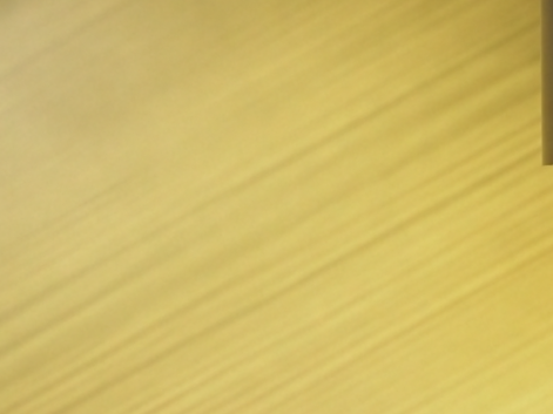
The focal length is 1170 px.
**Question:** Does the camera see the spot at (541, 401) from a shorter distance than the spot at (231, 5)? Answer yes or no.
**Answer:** no

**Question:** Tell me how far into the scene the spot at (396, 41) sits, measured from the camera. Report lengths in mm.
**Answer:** around 233 mm

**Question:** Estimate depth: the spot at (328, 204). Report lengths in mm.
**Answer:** around 241 mm

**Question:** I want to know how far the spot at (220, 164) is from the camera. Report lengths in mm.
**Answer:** around 235 mm

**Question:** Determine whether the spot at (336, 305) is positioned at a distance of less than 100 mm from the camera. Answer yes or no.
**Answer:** no

